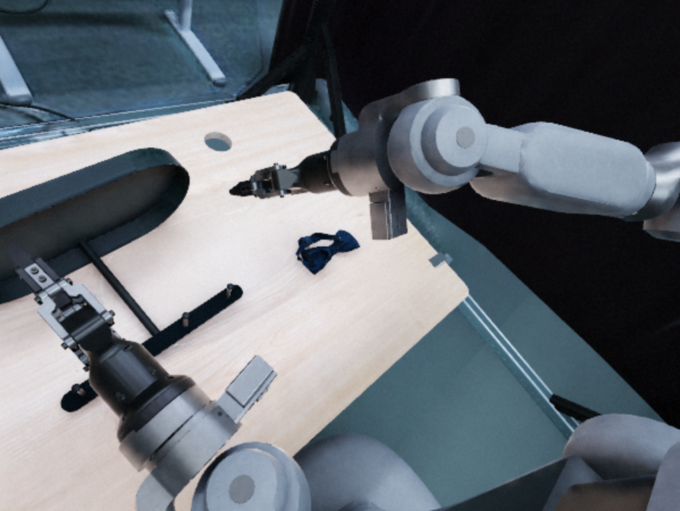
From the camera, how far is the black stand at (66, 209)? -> 476 mm.
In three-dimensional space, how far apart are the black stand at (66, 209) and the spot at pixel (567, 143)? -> 553 mm.
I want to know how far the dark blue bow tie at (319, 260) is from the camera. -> 683 mm.
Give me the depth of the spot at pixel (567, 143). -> 390 mm.
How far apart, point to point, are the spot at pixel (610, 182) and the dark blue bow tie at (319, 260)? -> 418 mm.
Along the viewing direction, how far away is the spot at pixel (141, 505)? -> 293 mm.
